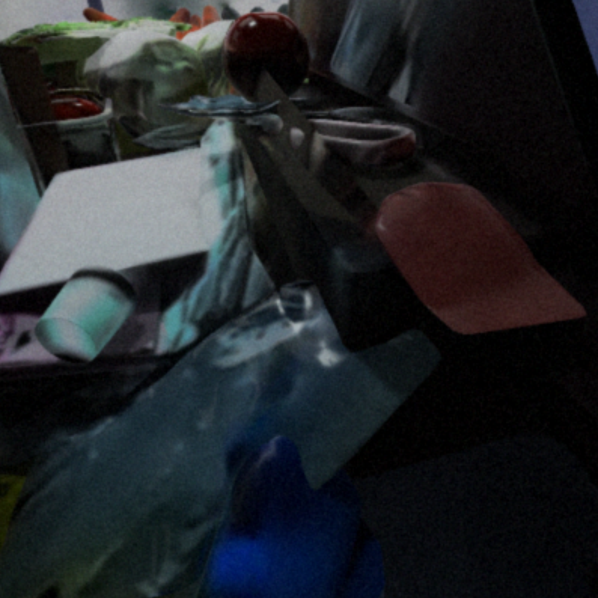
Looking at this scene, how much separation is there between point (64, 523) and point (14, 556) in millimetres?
25

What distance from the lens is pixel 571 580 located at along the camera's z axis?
0.247m

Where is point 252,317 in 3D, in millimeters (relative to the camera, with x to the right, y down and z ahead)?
(-19, 7, 193)

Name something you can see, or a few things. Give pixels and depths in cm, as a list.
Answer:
- translucent plastic bag [133,535]: 16.8 cm

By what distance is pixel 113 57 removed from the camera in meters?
0.439

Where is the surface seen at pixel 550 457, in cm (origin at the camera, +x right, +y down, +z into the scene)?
(13.1, 8.2, 25.0)

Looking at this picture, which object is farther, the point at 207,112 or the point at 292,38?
the point at 292,38

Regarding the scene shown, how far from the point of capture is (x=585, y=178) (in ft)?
0.444

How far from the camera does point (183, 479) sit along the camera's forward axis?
0.170 meters

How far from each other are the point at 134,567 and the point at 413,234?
142 mm

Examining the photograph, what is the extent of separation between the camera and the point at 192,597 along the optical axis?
21.5 centimetres

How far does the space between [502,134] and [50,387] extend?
0.722 ft

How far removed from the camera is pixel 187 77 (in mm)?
406

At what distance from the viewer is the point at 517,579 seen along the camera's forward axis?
11.91 inches

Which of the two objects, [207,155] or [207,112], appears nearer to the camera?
[207,112]

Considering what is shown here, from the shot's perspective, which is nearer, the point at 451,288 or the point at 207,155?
the point at 451,288

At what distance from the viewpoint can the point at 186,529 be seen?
0.165 metres

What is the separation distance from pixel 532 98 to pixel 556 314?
71mm
